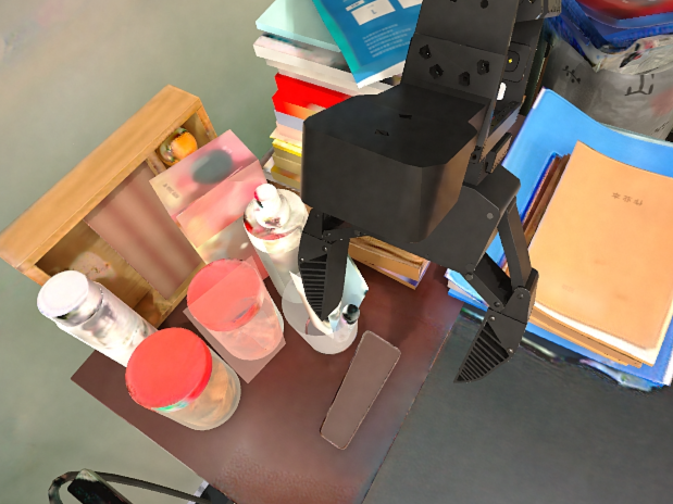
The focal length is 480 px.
sensor-to-kraft notebook at (613,217) distance - 49.3 cm
sensor-to-translucent pink sheet at (248,340) distance - 46.4 cm
sensor-to-tall white bottle at (109,331) distance - 41.8 cm
sensor-to-point at (148,314) distance - 56.6 cm
